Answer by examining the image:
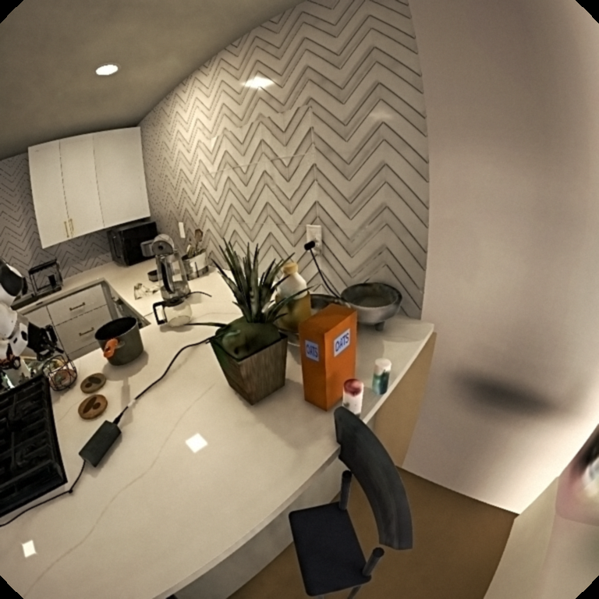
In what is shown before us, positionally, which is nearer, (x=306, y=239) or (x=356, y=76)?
(x=356, y=76)

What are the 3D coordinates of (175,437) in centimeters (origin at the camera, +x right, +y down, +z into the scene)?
(-28.5, 31.5, 54.6)

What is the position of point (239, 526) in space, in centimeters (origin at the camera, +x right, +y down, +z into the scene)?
(-10.2, 38.3, 35.9)

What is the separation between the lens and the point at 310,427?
0.569 meters

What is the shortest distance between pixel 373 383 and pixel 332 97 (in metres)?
0.972

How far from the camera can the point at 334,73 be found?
2.616ft

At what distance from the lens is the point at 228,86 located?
3.779ft

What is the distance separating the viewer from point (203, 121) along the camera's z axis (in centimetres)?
138.4

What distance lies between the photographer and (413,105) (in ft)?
2.244

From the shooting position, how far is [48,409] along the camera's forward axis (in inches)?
22.34

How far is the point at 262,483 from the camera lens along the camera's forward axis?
0.442 m

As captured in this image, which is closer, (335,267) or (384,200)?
(384,200)

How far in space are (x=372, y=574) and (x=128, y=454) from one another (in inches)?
43.91

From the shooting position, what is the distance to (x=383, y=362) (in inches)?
24.32

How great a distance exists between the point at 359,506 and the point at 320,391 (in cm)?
99.9

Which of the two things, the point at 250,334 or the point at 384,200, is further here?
the point at 384,200

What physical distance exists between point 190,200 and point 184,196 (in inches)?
3.95
